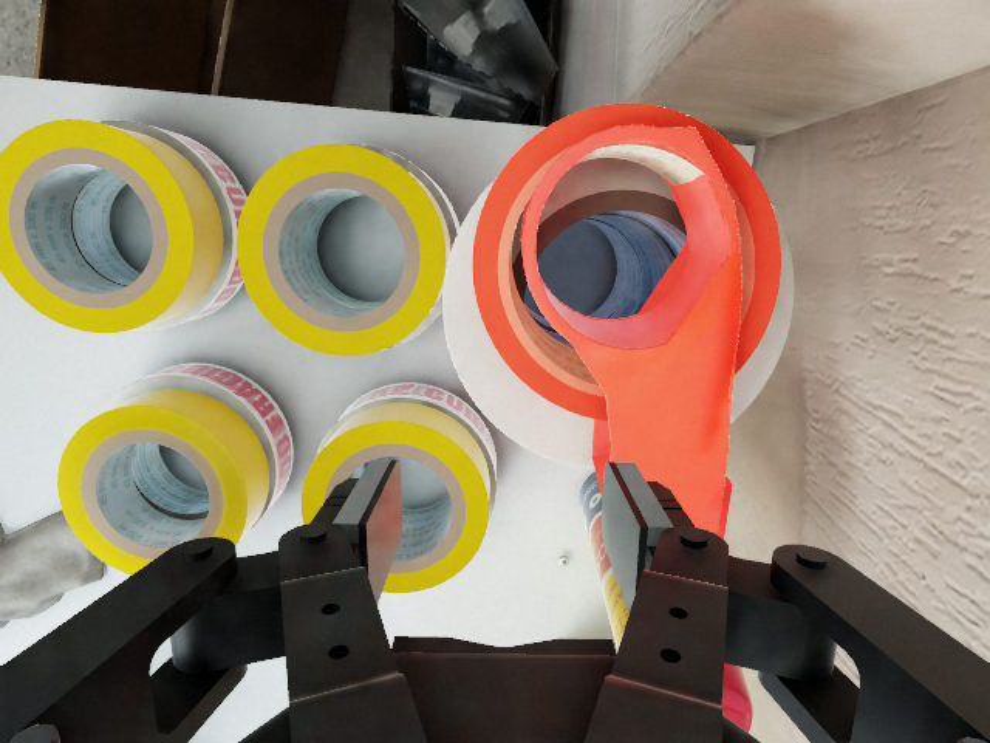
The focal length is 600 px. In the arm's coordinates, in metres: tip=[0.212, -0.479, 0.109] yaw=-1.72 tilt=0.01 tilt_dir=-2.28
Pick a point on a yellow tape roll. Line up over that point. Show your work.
Yellow tape roll: at (45, 198)
Going straight down, the gripper lands at: (499, 385)
Offset right in the picture ≈ -0.287 m
Offset up in the picture ≈ 0.080 m
Picture right, in the arm's axes = (cos(yaw), sin(yaw)) = (cos(-1.72), sin(-1.72)) = (-0.149, -0.989)
Picture up, in the arm's axes = (-sin(yaw), cos(yaw)) = (0.989, -0.149)
Move = offset right · picture right + offset up · picture up = -0.287 · (-0.149, -0.989) + 0.080 · (0.989, -0.149) = (0.122, 0.272) m
Target = tip + move = (0.212, -0.479) + (0.122, 0.272) = (0.334, -0.207) m
Length of the move = √(0.122² + 0.272²) = 0.298 m
Lined up before the move (within 0.02 m)? 0.298 ≥ 0.02, so no
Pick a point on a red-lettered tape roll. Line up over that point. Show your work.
Red-lettered tape roll: at (225, 390)
Going straight down, the gripper lands at: (499, 385)
Offset right in the picture ≈ -0.197 m
Offset up in the picture ≈ -0.052 m
Picture right, in the arm's axes = (cos(yaw), sin(yaw)) = (cos(-1.72), sin(-1.72)) = (-0.149, -0.989)
Picture up, in the arm's axes = (-sin(yaw), cos(yaw)) = (0.989, -0.149)
Move = offset right · picture right + offset up · picture up = -0.197 · (-0.149, -0.989) + (-0.052) · (0.989, -0.149) = (-0.022, 0.203) m
Target = tip + move = (0.212, -0.479) + (-0.022, 0.203) = (0.190, -0.276) m
Length of the move = √((-0.022)² + 0.203²) = 0.204 m
Lined up before the move (within 0.02 m)? 0.204 ≥ 0.02, so no
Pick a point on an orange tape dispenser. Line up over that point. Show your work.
Orange tape dispenser: at (681, 434)
Going straight down, the gripper lands at: (499, 385)
Offset right in the picture ≈ 0.061 m
Offset up in the picture ≈ -0.001 m
Picture right, in the arm's axes = (cos(yaw), sin(yaw)) = (cos(-1.72), sin(-1.72)) = (-0.149, -0.989)
Picture up, in the arm's axes = (-sin(yaw), cos(yaw)) = (0.989, -0.149)
Move = offset right · picture right + offset up · picture up = 0.061 · (-0.149, -0.989) + (-0.001) · (0.989, -0.149) = (-0.010, -0.060) m
Target = tip + move = (0.212, -0.479) + (-0.010, -0.060) = (0.202, -0.539) m
Length of the move = √((-0.010)² + (-0.060)²) = 0.061 m
Lined up before the move (within 0.02 m)? 0.061 ≥ 0.02, so no
